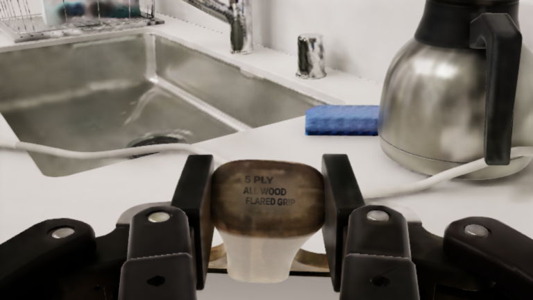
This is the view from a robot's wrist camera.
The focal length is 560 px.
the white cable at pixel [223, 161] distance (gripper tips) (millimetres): 436
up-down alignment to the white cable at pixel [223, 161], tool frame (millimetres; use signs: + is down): 156
